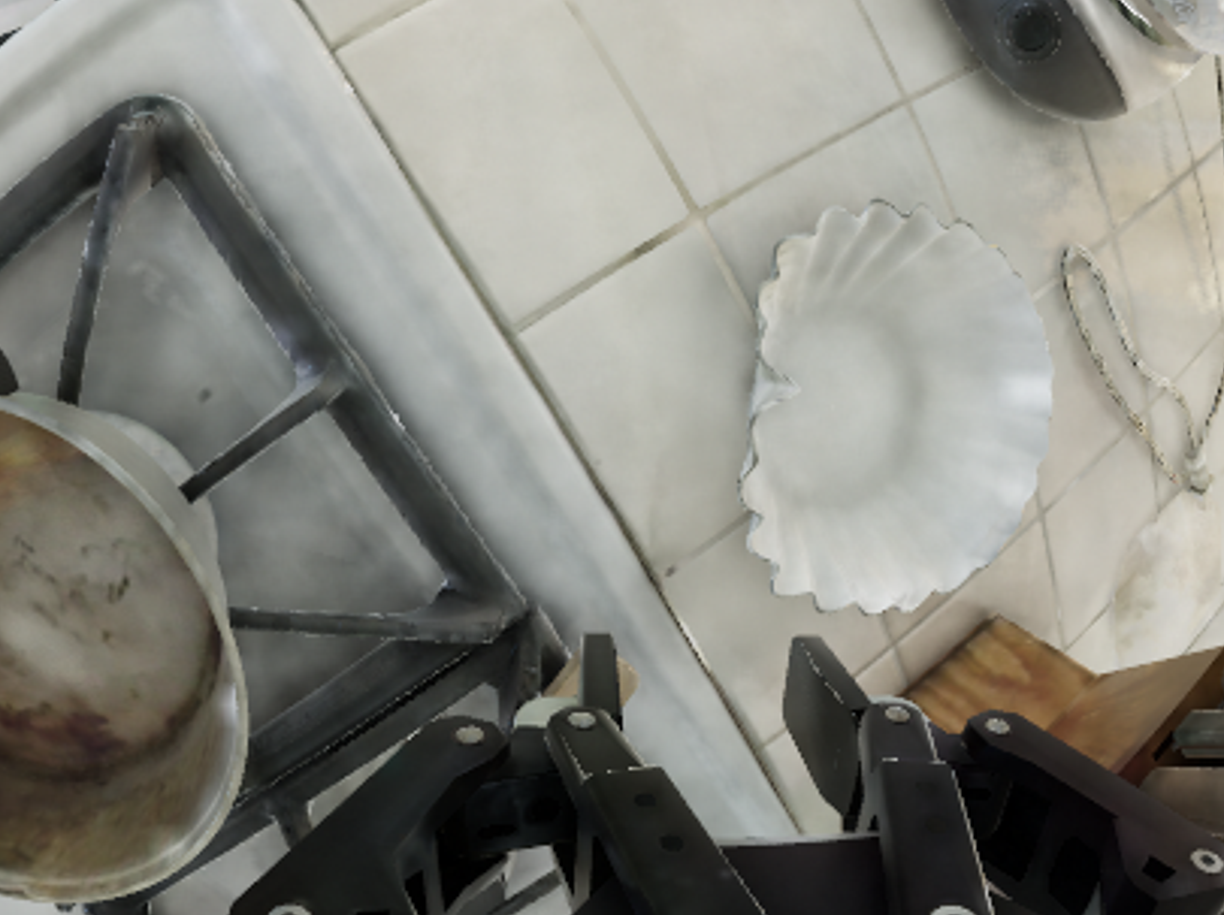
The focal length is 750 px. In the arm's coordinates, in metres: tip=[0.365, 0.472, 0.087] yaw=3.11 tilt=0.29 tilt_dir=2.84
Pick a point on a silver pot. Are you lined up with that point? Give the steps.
Silver pot: pixel (31, 683)
Going straight down, the gripper lands at: (565, 514)
Error right in the picture ≈ -0.198 m
Error up in the picture ≈ -0.040 m
Picture right, in the arm's axes = (cos(yaw), sin(yaw)) = (cos(3.11), sin(3.11)) = (-1.000, 0.032)
Picture up, in the arm's axes = (-sin(yaw), cos(yaw)) = (-0.032, -1.000)
Move = error right * picture right + error up * picture up = -0.198 * (-1.000, 0.032) + (-0.040) * (-0.032, -1.000) = (0.199, 0.034) m
New position = tip + move = (0.365, 0.472) + (0.199, 0.034) = (0.564, 0.506) m
Distance to move = sqrt(0.199^2 + 0.034^2) = 0.202 m
Lined up (within 0.02 m)? 0.202 >= 0.02, so no
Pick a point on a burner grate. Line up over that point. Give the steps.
Burner grate: pixel (397, 668)
Going straight down, the gripper lands at: (565, 514)
Error right in the picture ≈ -0.064 m
Error up in the picture ≈ -0.056 m
Picture right, in the arm's axes = (cos(yaw), sin(yaw)) = (cos(3.11), sin(3.11)) = (-1.000, 0.032)
Picture up, in the arm's axes = (-sin(yaw), cos(yaw)) = (-0.032, -1.000)
Move = error right * picture right + error up * picture up = -0.064 * (-1.000, 0.032) + (-0.056) * (-0.032, -1.000) = (0.066, 0.054) m
New position = tip + move = (0.365, 0.472) + (0.066, 0.054) = (0.431, 0.526) m
Distance to move = sqrt(0.066^2 + 0.054^2) = 0.085 m
Already lined up (within 0.02 m)? 0.085 >= 0.02, so no
